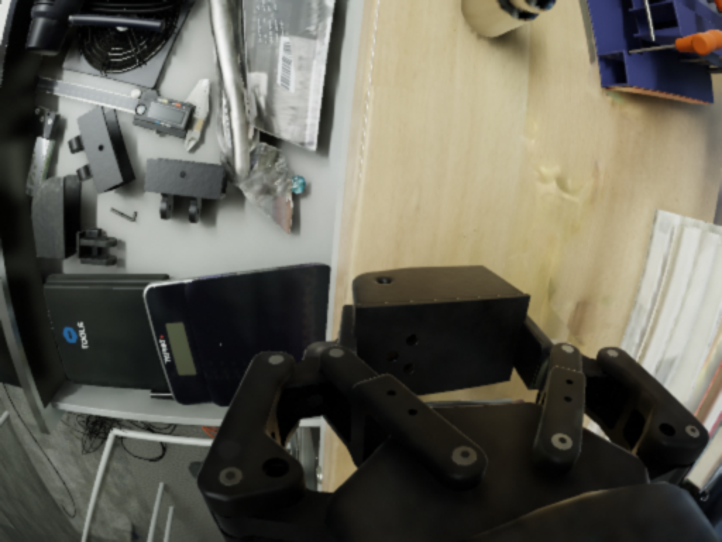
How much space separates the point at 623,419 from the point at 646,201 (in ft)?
0.952

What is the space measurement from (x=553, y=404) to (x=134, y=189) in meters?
0.378

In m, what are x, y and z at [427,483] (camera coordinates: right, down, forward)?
(0.015, 0.046, 0.068)

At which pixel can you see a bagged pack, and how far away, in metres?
(285, 92), 0.290 metres

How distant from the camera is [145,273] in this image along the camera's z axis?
1.097 feet

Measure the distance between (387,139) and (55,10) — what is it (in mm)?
345

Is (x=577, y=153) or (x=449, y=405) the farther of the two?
(x=577, y=153)

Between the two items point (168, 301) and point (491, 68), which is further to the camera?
point (168, 301)

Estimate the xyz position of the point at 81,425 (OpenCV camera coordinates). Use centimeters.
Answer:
(-126.3, 69.7, 116.0)

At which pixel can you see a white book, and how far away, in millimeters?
[680, 304], 242 millimeters

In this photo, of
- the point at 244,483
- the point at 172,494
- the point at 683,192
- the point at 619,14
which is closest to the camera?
the point at 244,483

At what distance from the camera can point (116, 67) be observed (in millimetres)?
259

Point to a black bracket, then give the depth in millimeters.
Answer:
[464, 325], 137 millimeters

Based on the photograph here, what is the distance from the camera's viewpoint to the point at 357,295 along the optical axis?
13.6 centimetres

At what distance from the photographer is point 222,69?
25.2cm

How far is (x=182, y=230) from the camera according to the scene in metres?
0.331

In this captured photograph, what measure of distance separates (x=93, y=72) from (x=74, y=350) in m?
0.303

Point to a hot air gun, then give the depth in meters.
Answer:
(50, 43), 0.198 meters

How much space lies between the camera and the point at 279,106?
0.961 feet

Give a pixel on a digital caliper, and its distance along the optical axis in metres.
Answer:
(188, 122), 0.292 metres

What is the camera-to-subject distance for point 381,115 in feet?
0.659

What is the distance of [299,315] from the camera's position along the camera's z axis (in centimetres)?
34.9

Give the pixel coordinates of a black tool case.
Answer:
[120,357]
